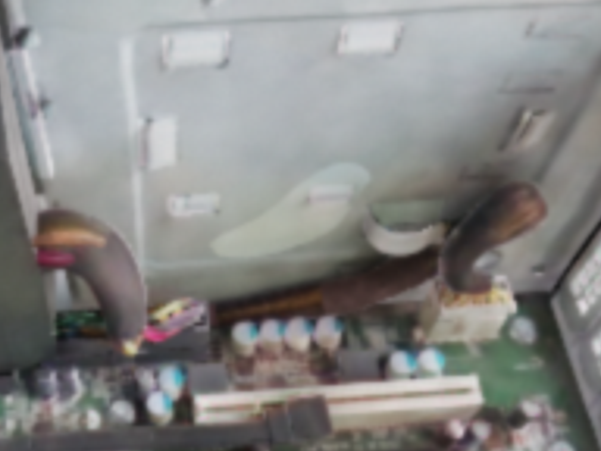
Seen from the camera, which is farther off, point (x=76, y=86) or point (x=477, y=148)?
point (x=477, y=148)

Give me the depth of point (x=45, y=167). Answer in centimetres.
approx. 21.2 cm

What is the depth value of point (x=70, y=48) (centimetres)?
approx. 18.6 cm

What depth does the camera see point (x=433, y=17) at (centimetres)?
approx. 20.0 cm

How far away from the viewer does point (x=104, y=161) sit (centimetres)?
approx. 22.1 cm

